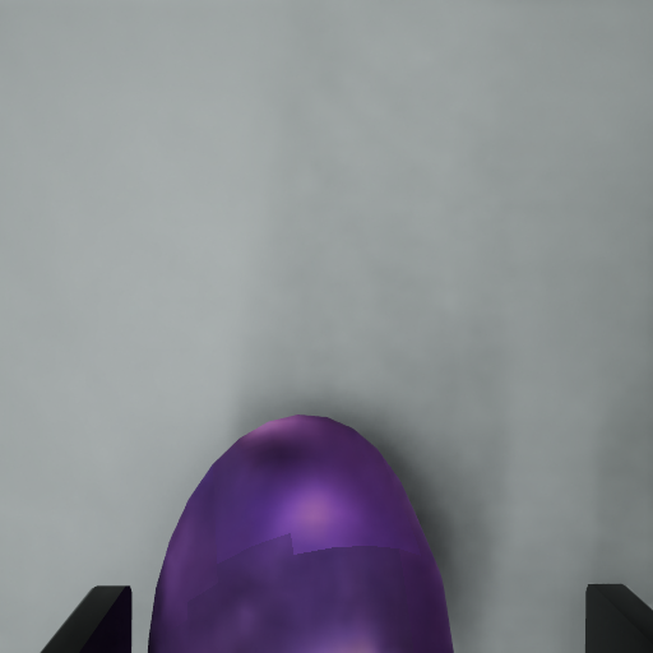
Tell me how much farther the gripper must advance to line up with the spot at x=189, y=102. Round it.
About 3 centimetres.

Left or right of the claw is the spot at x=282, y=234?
Left.

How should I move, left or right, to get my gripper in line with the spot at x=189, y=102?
Left.

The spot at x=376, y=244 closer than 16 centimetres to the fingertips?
Yes.

